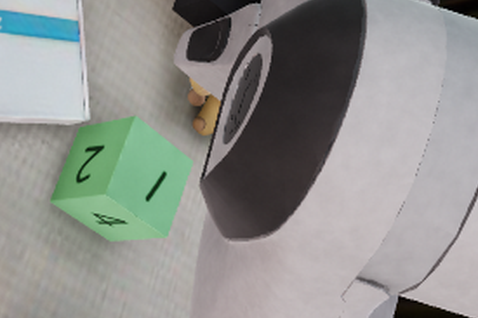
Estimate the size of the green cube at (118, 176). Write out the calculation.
Actual size ≈ 9.1 cm
Opposite edges: (67, 156), (179, 201)
Apparent size = √((179 - 67)² + (201 - 156)²) = 121 px
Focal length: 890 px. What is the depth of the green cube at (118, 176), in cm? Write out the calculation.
Distance from the camera = focal length · actual size / apparent size = 890 · 9.1 / 121 = 66.9 cm
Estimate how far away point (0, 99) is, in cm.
60.7
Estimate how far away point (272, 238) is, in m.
0.286
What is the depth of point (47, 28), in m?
0.639
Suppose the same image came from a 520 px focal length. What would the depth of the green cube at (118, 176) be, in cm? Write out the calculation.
Distance from the camera = focal length · actual size / apparent size = 520 · 9.1 / 121 = 39.1 cm
